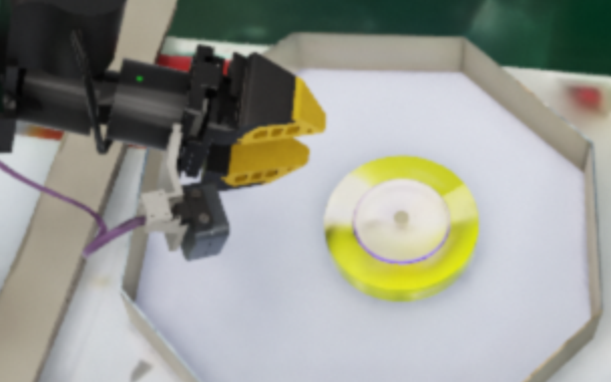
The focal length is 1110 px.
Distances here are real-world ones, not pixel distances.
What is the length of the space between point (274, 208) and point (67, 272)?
0.560 ft

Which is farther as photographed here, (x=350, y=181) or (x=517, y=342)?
(x=350, y=181)

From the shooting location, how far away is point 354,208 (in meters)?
0.905

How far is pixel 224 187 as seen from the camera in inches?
31.88

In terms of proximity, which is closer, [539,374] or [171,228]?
[171,228]

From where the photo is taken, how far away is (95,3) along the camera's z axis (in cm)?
68.3

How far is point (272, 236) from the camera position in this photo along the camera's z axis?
0.924 meters

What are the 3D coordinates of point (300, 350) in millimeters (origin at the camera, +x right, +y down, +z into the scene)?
(-3, 122, 869)

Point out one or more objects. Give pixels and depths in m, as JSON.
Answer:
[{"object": "yellow tape roll", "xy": [368, 228], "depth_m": 0.899}, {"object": "long beige strip", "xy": [35, 282], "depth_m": 0.893}]

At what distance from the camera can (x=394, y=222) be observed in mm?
891

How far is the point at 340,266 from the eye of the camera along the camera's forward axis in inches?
34.60

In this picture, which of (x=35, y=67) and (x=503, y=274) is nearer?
(x=35, y=67)

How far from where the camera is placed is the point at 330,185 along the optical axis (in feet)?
3.099

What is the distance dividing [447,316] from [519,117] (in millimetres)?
199

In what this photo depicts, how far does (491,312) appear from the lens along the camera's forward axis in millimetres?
871

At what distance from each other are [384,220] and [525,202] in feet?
0.399

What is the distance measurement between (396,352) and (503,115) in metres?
0.241

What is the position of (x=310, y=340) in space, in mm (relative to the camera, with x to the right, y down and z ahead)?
(4, 115, 873)
